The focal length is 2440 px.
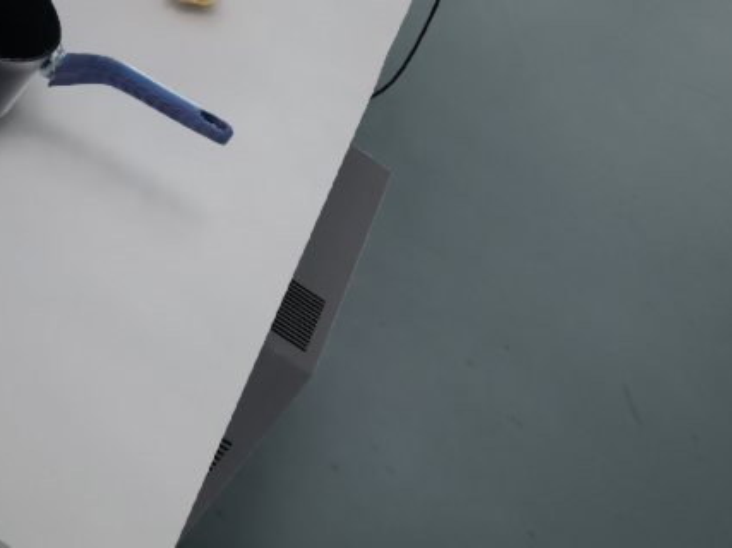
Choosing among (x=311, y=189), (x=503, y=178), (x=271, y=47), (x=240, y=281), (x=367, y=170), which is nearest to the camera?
(x=240, y=281)

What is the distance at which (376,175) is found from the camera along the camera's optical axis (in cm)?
312.2

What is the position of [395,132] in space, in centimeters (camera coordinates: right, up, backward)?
(4.9, 23.9, -412.8)

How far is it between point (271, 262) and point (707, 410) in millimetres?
1958

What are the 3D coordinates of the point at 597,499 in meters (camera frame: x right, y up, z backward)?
(0.349, -0.340, -3.677)

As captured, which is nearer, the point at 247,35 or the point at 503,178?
the point at 247,35

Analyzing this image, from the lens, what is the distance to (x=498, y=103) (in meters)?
4.42

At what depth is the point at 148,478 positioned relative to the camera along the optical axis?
6.262 ft

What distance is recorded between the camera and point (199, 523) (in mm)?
3120

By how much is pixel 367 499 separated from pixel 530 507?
31.6 cm

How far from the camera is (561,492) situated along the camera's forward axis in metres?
3.64

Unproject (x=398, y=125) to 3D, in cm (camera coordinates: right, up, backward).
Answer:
(5.5, 25.3, -415.2)

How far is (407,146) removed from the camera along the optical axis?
4118 millimetres

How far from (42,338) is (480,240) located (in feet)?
6.97

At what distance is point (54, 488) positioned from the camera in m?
1.84

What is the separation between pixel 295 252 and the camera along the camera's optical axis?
225.6 cm

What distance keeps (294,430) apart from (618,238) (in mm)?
1116

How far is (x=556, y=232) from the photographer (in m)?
4.20

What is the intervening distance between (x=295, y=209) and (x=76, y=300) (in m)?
0.35

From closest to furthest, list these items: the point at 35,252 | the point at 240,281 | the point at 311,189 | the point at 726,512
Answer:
the point at 35,252 < the point at 240,281 < the point at 311,189 < the point at 726,512

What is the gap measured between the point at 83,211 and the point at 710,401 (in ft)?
7.04

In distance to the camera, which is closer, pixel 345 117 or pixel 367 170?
pixel 345 117

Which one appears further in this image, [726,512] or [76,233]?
[726,512]
